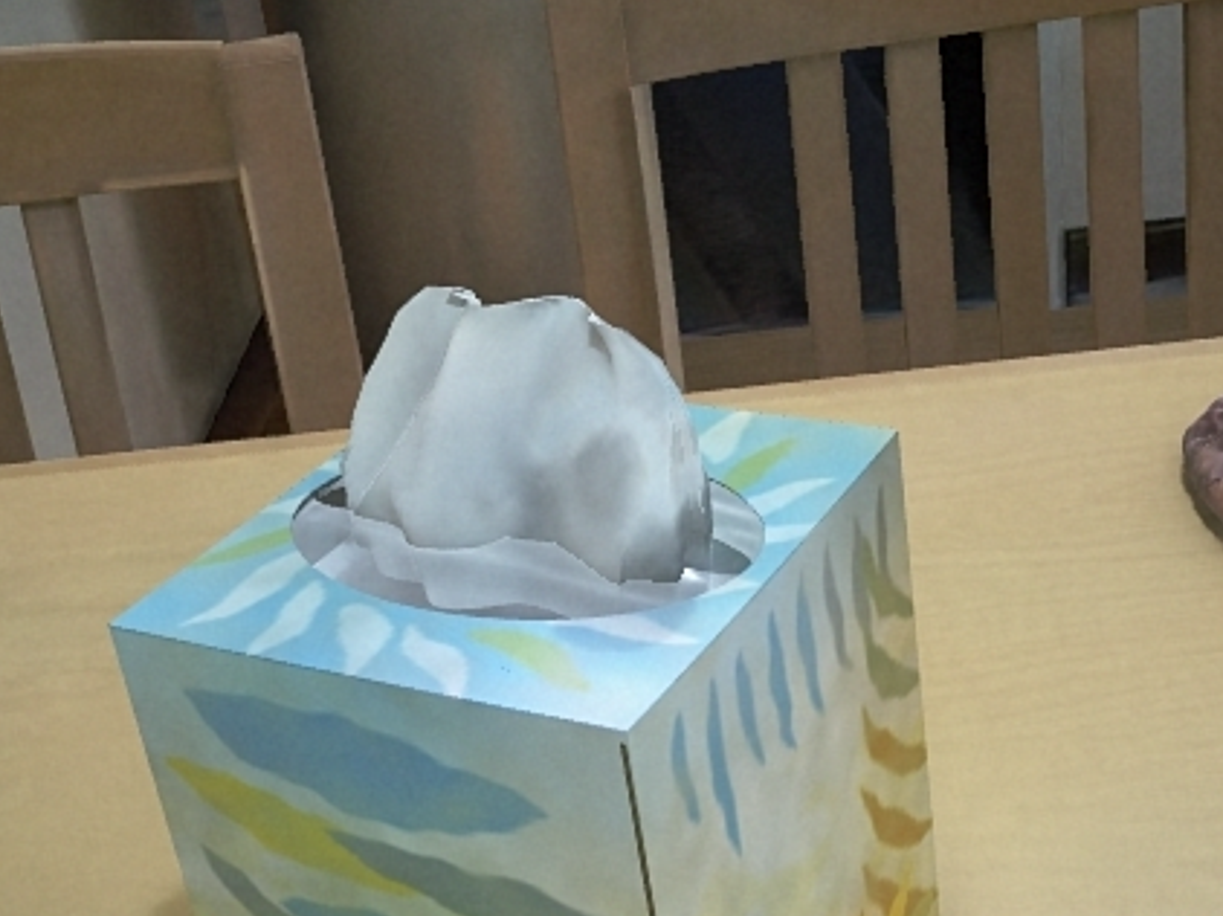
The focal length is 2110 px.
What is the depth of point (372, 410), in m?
0.406
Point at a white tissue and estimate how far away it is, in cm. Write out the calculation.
Pixel: (563, 427)
Edge pixels: (521, 538), (566, 295)
Size in pixels = √((566 - 521)² + (538 - 295)²) = 247 px
Physical size ≈ 4.5 cm
Distance = focal length × physical size / size in pixels = 2110 × 4.5 / 247 = 38.4 cm
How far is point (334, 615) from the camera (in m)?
0.378
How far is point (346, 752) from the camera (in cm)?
37.0
